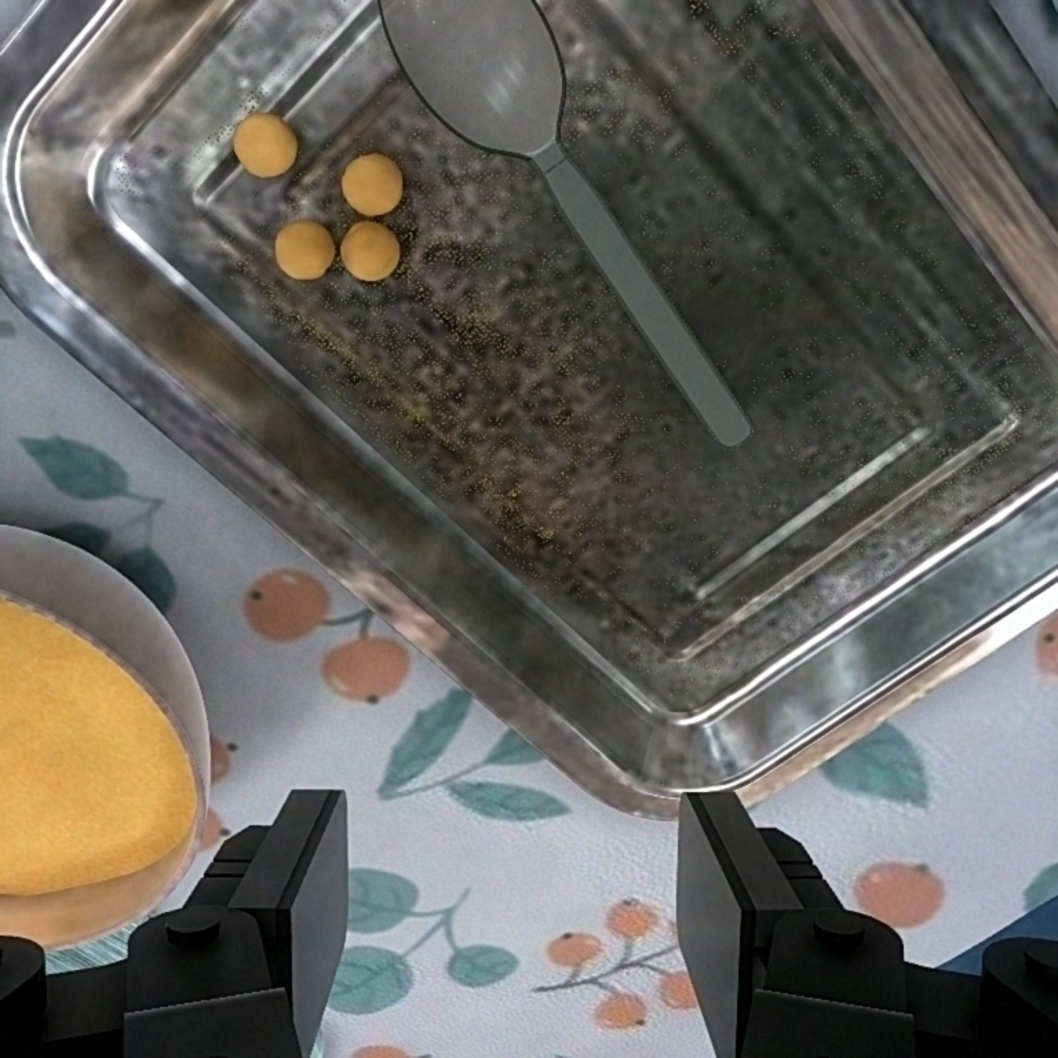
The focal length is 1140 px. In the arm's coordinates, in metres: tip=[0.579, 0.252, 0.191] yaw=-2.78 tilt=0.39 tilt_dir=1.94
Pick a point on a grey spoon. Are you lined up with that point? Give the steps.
Grey spoon: at (524, 42)
Spot straight below the gripper: (511, 414)
Error right in the image ≈ 0.003 m
Error up in the image ≈ 0.083 m
Image right, in the arm's axes = (cos(yaw), sin(yaw)) = (cos(-2.78), sin(-2.78)) = (-0.935, -0.354)
Image up, in the arm's axes = (-sin(yaw), cos(yaw)) = (0.354, -0.935)
Move = error right × image right + error up × image up = 0.003 × (-0.935, -0.354) + 0.083 × (0.354, -0.935) = (0.027, -0.079) m
Goal = tip + move = (0.579, 0.252) + (0.027, -0.079) = (0.606, 0.173) m
Length of the move = √(0.027² + (-0.079)²) = 0.083 m
Lined up (within 0.02 m)? 0.083 ≥ 0.02, so no
